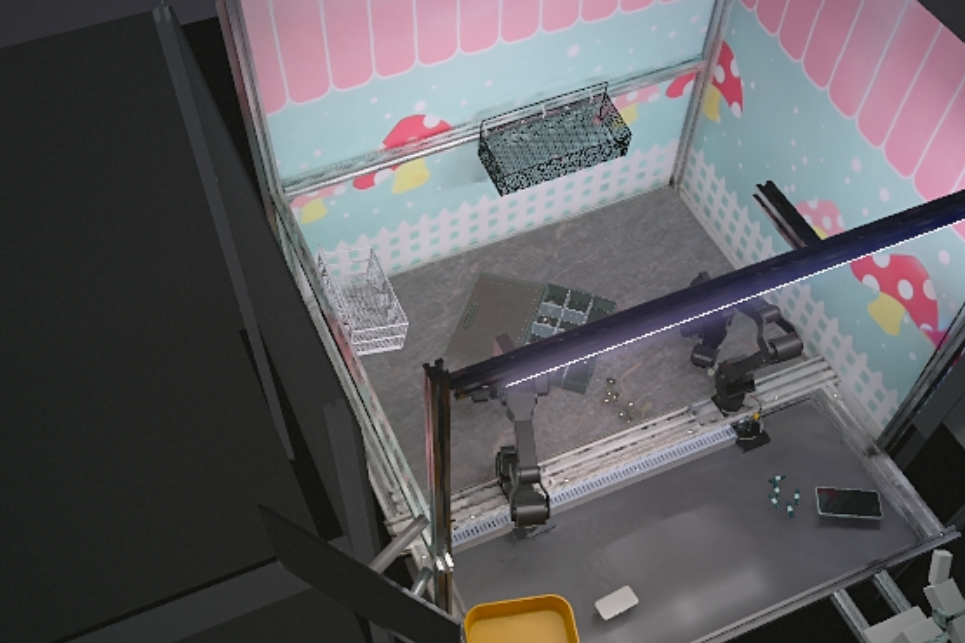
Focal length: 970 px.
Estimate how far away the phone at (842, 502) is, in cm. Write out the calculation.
Actual size ~ 15.3 cm
Opposite edges: (817, 501), (881, 505)
Size in pixels = sqrt((881 - 817)**2 + (505 - 501)**2) = 64 px
Depth = focal length * actual size / size in pixels = 970 * 15.3 / 64 = 231.9 cm
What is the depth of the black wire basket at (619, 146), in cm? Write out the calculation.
Actual size ~ 37.9 cm
Opposite edges: (481, 162), (620, 115)
Size in pixels = sqrt((620 - 481)**2 + (162 - 115)**2) = 147 px
Depth = focal length * actual size / size in pixels = 970 * 37.9 / 147 = 250.1 cm
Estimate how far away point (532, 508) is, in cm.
202.9
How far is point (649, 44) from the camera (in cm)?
249.2
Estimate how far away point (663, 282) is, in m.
2.73
